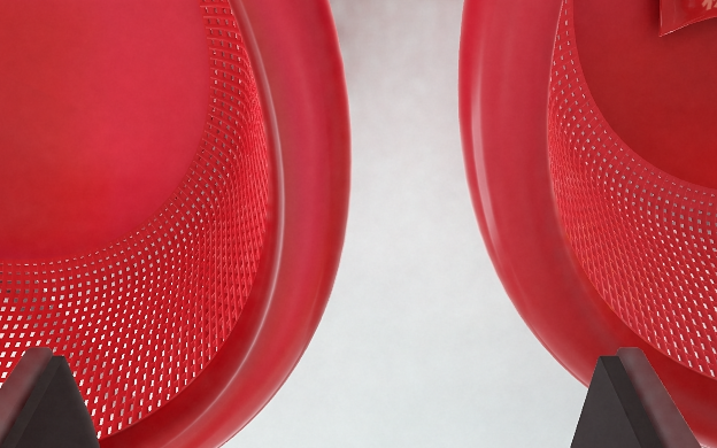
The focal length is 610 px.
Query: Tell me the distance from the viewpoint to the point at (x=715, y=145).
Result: Close to 29 centimetres.
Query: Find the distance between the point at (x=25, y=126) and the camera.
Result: 28 centimetres or so.
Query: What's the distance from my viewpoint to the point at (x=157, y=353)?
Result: It's about 26 centimetres away.
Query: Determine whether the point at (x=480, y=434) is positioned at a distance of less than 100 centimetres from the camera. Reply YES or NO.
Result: YES.
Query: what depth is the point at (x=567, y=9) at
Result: The depth is 25 centimetres.
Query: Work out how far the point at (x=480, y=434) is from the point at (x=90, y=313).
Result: Close to 27 centimetres.
